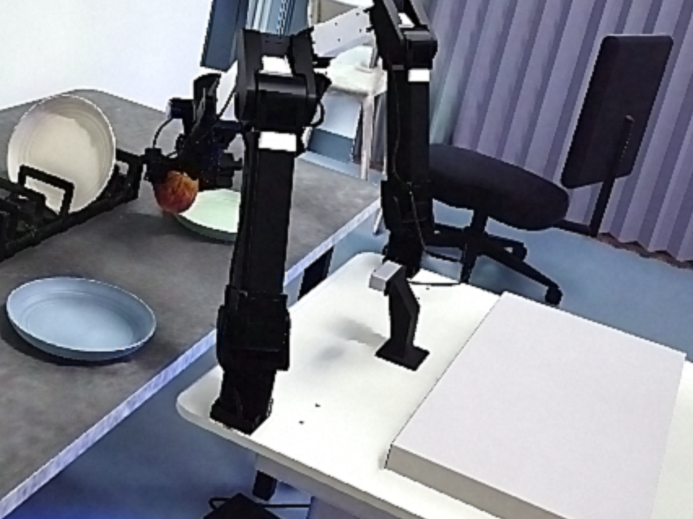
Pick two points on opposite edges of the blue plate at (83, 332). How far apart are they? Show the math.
Actual size ≈ 18.8 cm
Edge pixels: (10, 319), (154, 319)
Apparent size = 154 - 10 = 144 px
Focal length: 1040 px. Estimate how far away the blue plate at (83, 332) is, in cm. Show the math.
Depth = focal length · actual size / apparent size = 1040 · 18.8 / 144 = 135.8 cm
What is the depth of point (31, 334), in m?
1.278
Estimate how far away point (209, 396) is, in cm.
127.1
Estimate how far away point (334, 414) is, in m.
1.279
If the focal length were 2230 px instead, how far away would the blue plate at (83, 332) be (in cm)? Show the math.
Depth = focal length · actual size / apparent size = 2230 · 18.8 / 144 = 291.1 cm
